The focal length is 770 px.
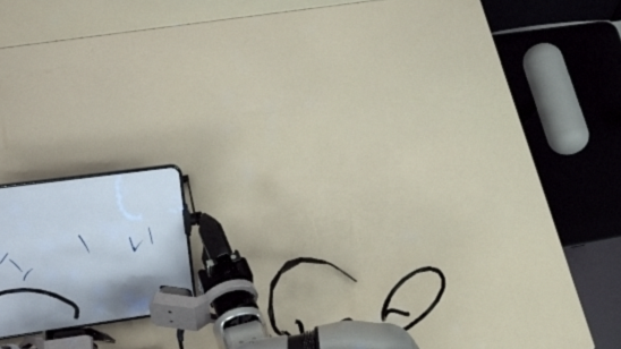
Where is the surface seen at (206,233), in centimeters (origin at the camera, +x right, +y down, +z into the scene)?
(-12.6, 7.2, 92.8)

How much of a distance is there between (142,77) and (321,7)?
11.96 inches

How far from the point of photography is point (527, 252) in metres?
1.12

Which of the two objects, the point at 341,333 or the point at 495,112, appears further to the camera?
the point at 495,112

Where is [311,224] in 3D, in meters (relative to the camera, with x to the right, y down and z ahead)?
(0.001, 0.071, 1.088)

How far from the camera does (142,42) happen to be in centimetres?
114.6

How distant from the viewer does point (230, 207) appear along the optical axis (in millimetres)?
1081

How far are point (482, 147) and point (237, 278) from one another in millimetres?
459

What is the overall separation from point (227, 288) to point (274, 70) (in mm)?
403

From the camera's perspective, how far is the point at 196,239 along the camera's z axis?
1.06m

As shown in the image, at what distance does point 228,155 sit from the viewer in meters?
1.11

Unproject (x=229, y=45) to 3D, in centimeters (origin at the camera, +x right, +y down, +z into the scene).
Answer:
(-12.4, -19.6, 116.4)

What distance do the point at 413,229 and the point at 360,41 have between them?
30.9 centimetres

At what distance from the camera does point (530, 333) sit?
3.538 ft

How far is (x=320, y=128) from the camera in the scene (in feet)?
3.73

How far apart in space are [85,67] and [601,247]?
141.9 centimetres

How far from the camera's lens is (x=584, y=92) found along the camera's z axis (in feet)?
5.21

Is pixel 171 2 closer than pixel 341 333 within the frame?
No

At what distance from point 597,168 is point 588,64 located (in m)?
0.23

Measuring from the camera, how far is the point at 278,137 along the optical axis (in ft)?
3.69
